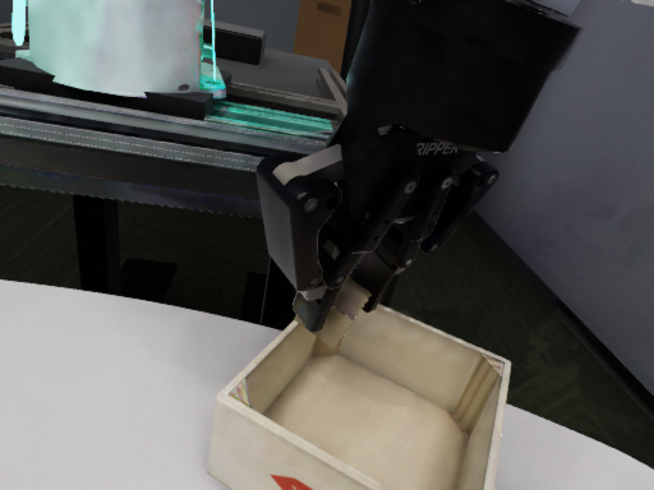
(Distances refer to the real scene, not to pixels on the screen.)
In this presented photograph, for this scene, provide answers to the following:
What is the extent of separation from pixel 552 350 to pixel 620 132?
0.923m

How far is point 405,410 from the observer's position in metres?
0.296

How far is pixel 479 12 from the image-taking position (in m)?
0.125

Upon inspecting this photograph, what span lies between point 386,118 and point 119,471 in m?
0.224

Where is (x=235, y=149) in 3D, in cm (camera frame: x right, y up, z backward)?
(-8.0, 8.4, -37.7)

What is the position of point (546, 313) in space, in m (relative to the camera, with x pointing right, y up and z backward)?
(0.991, -0.309, -1.940)

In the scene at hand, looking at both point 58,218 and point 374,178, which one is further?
point 58,218

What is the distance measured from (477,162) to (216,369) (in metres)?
0.218

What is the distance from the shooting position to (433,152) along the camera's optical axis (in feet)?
0.599

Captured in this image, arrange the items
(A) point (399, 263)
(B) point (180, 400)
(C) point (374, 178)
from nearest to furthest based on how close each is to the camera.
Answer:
(C) point (374, 178) → (A) point (399, 263) → (B) point (180, 400)

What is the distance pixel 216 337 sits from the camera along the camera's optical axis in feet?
1.084

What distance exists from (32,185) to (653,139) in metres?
1.936

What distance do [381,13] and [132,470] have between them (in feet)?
0.816

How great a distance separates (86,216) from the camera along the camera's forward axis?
906mm

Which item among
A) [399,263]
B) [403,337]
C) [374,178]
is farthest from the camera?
[403,337]

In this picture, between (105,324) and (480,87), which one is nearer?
(480,87)

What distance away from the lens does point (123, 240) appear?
5.861 ft

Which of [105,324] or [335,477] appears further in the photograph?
[105,324]

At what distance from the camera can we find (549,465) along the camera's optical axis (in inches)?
11.25

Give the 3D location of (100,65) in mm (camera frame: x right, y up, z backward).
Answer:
(-182, 144, -344)

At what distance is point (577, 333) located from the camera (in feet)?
5.952

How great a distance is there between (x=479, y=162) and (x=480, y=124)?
0.274ft

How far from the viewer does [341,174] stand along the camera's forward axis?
0.551 ft
